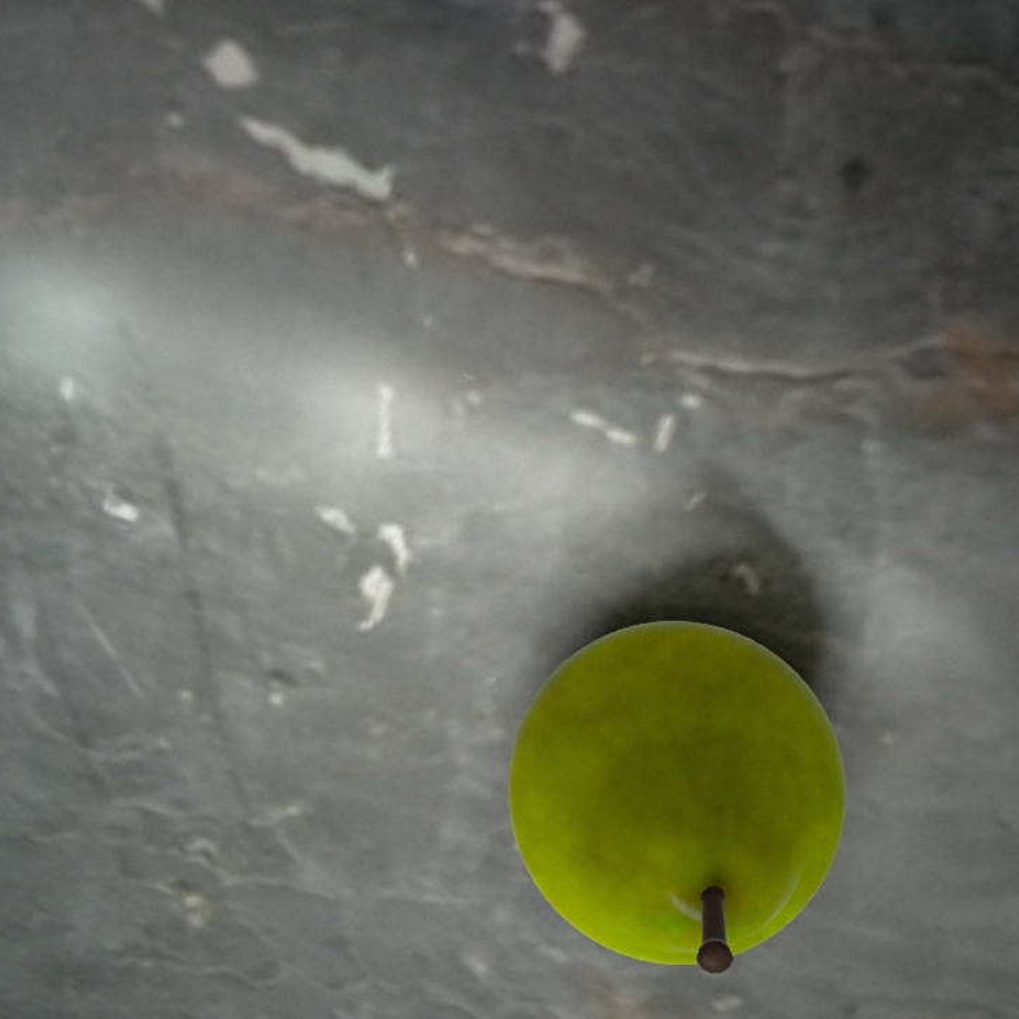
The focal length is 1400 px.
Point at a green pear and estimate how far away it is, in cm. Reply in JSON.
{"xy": [695, 767], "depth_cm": 11.7}
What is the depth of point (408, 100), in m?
0.12
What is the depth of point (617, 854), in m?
0.12
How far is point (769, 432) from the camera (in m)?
0.13
